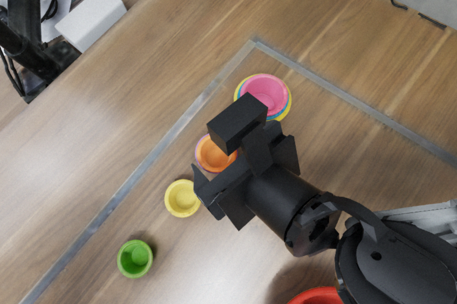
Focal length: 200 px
Q1. What distance is the small yellow stacking cup at <183, 203> from the camera at?
A) 13 inches B) 42 inches C) 7 inches D) 23 inches
A1. A) 13 inches

Q2. How wide is the green stacking cup at <137, 259>, so I know how far to open the claw?
A) 6 inches B) 3 inches C) 2 inches D) 1 inch
A2. C) 2 inches

Q3. What's the depth to the green stacking cup at <137, 259>?
A) 8 inches B) 5 inches C) 12 inches
A3. C) 12 inches

Q4. How far would I have to move to get from the green stacking cup at <137, 259> to the small yellow stacking cup at <183, 203> in a straight line?
A) 4 inches B) 7 inches
A4. A) 4 inches

